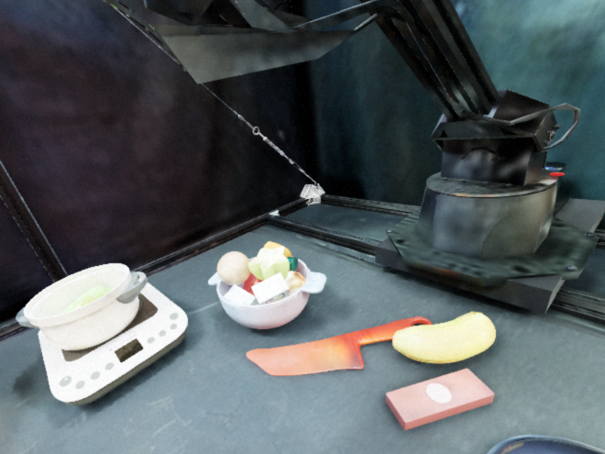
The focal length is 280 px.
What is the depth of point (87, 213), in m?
0.480
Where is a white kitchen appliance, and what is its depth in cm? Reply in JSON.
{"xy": [82, 374], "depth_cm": 29.5}
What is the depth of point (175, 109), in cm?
51.9
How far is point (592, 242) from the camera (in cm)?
30.6
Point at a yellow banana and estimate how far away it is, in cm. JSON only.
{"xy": [458, 339], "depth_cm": 24.5}
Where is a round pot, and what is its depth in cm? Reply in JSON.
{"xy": [65, 327], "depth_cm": 30.2}
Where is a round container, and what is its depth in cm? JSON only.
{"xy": [269, 318], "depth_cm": 31.3}
